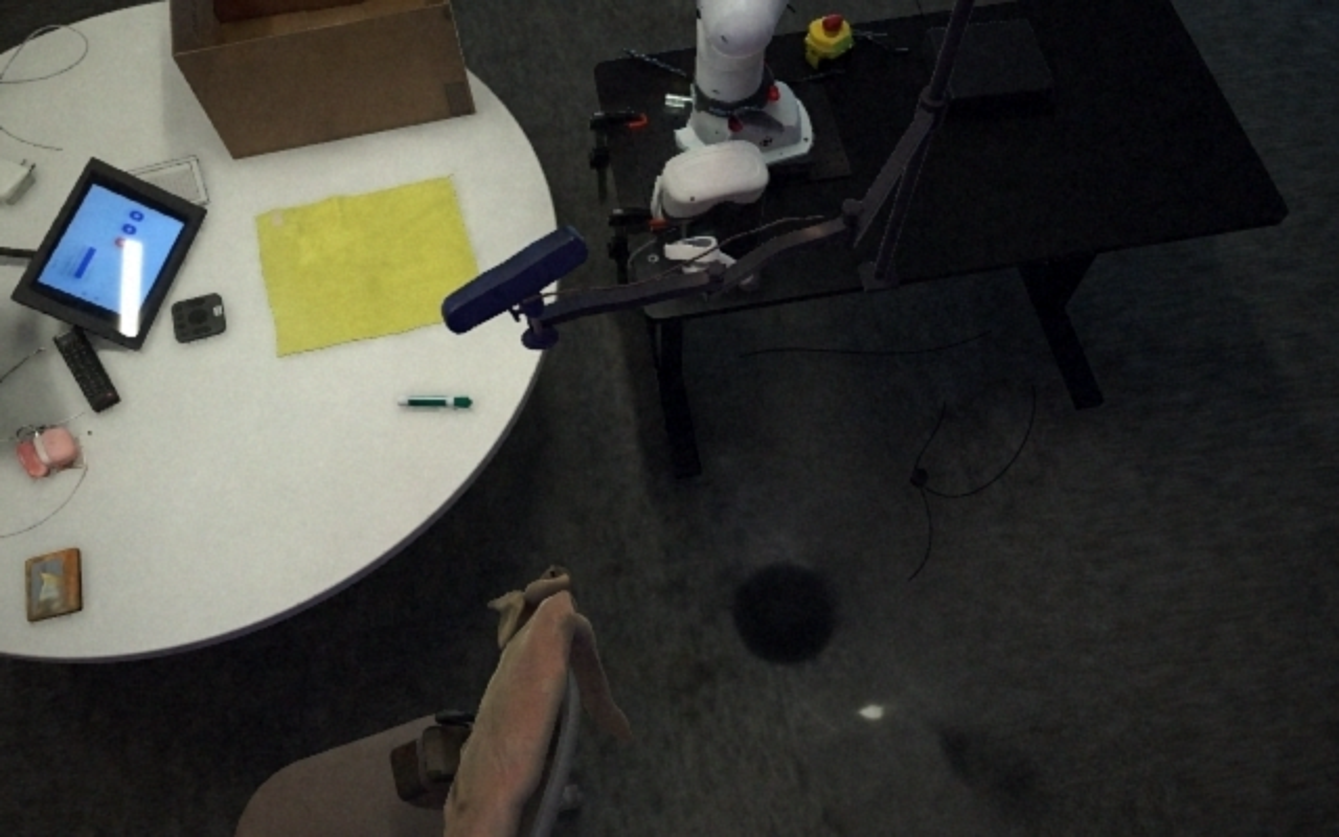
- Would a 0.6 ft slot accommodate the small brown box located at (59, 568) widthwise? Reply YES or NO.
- YES
